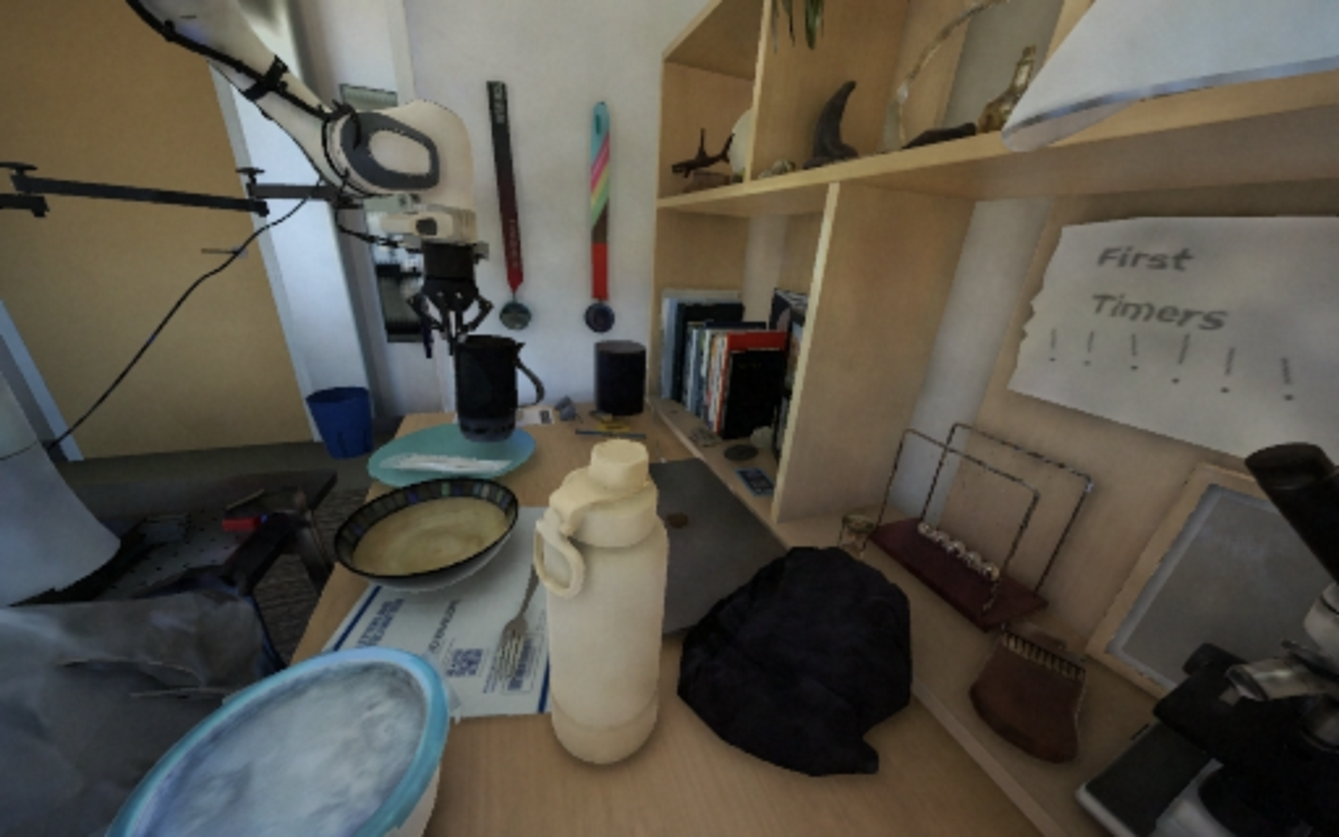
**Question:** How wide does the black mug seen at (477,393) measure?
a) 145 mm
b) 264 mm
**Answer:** a) 145 mm

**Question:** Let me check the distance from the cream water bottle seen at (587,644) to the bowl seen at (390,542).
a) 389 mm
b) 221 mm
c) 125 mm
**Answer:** a) 389 mm

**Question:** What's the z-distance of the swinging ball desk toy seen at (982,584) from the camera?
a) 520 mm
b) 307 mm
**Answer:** a) 520 mm

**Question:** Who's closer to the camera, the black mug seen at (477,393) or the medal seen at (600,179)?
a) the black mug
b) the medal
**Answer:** a) the black mug

